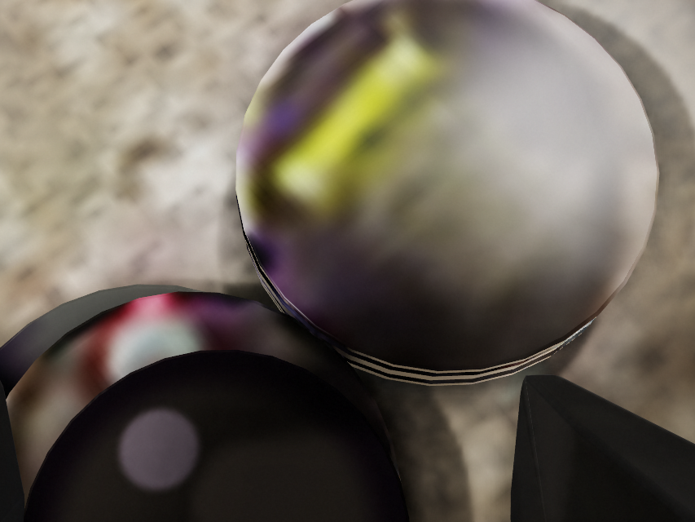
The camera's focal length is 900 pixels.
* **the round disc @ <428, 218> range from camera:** 8.5cm
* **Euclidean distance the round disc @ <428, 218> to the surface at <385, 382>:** 1.7cm
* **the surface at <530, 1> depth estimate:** 9.3cm
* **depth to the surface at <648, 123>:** 8.9cm
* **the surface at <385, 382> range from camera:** 9.0cm
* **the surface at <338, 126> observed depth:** 8.8cm
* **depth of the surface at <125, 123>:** 9.8cm
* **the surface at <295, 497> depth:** 7.9cm
